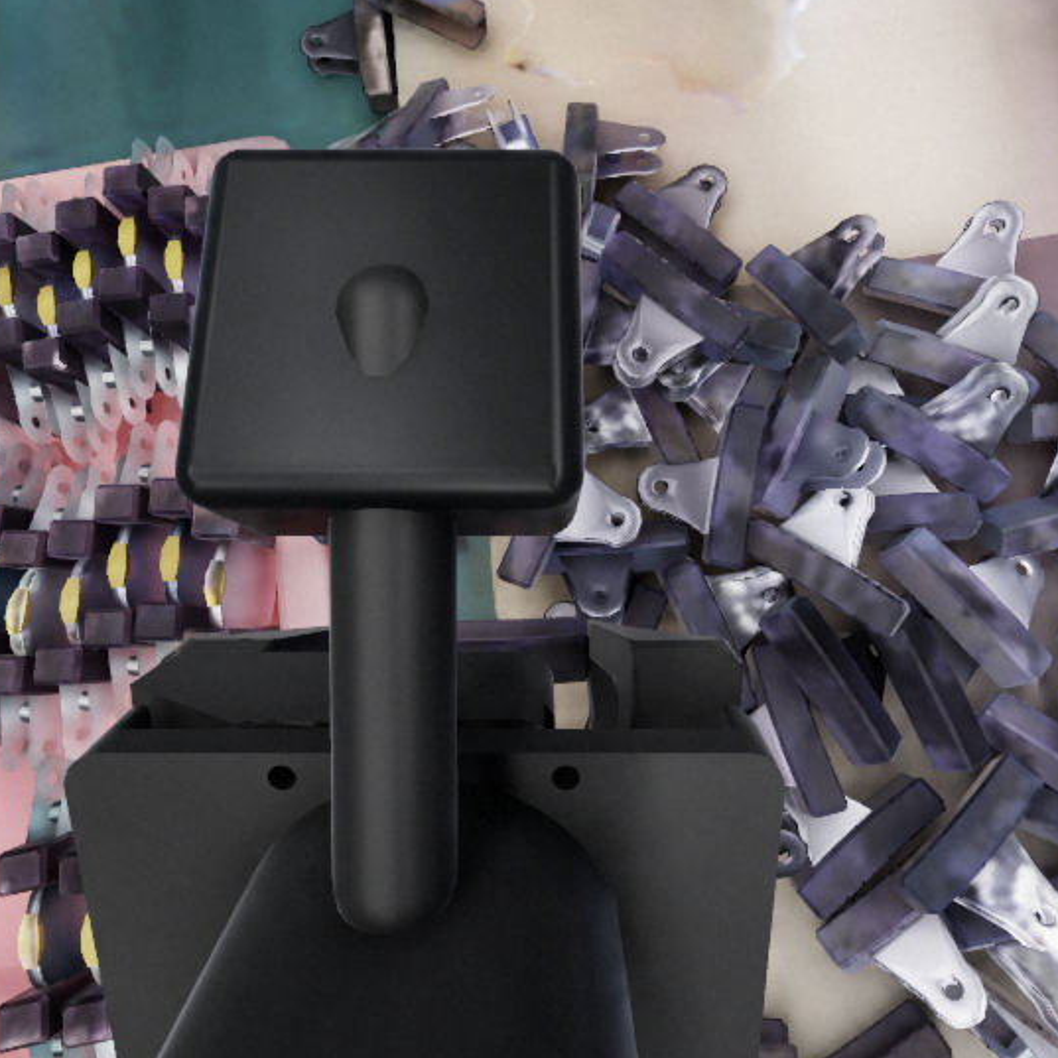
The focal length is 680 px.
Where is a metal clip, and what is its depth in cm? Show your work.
Position in the image: (690, 489)
Opposite edges: (644, 469), (754, 487)
Apparent size = √((754 − 644)² + (487 − 469)²) = 111 px
Actual size ≈ 4.0 cm
Depth = focal length × actual size ÷ apparent size = 680 × 4.0 ÷ 111 = 24.5 cm
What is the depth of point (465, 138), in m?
0.318
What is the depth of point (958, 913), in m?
0.235
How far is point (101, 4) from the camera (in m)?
0.362
